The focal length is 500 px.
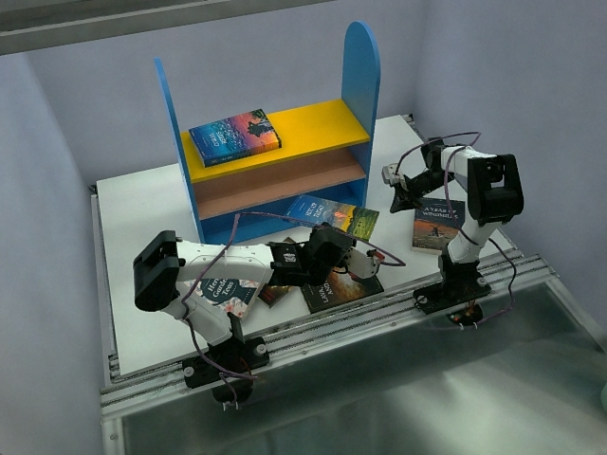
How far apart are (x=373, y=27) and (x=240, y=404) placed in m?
1.209

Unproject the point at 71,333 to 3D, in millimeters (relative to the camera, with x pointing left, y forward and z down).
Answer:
(497, 1077, 227)

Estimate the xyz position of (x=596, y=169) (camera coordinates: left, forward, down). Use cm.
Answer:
(-67.8, 116.4, -13.5)

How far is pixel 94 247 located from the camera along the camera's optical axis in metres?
1.544

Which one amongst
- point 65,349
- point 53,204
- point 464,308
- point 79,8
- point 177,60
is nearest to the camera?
point 79,8

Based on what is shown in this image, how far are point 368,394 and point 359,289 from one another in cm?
28.9

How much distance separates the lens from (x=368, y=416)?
1.118 m

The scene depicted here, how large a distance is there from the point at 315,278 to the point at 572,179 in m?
0.718

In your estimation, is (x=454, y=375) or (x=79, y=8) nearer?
(x=79, y=8)

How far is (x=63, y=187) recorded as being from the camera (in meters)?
1.343

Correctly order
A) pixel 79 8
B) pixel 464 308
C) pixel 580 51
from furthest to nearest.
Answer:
pixel 464 308
pixel 580 51
pixel 79 8

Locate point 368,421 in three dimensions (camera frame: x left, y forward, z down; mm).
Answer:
(-144, 1111, 429)

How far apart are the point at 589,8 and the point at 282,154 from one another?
759 millimetres

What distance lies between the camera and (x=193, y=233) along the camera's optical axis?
150.3cm

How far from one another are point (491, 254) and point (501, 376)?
38.0cm

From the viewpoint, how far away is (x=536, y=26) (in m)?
1.224

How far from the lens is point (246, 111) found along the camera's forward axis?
168.3cm

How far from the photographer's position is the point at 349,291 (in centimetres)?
133.9

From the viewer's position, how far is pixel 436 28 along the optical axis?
64.20 inches

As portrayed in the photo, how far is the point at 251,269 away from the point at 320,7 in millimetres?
953

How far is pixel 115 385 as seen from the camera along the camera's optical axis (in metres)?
1.180

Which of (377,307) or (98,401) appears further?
(377,307)
